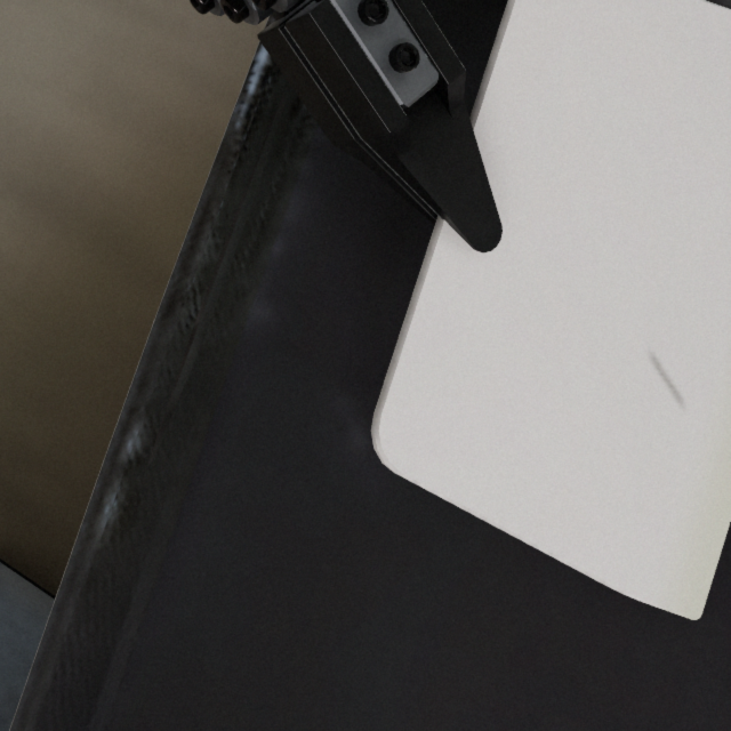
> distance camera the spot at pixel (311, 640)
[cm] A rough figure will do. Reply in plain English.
I'd estimate 35 centimetres.
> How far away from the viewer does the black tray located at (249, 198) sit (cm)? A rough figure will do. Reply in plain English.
Approximately 37 centimetres.
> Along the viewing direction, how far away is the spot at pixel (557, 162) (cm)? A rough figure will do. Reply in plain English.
Approximately 26 centimetres.
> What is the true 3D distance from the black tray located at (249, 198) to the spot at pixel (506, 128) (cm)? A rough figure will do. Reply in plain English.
About 13 centimetres, straight-line.
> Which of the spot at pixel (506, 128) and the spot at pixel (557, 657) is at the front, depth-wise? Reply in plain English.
The spot at pixel (506, 128) sits closer.
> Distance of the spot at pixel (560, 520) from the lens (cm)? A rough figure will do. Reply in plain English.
Roughly 27 centimetres from the viewpoint.
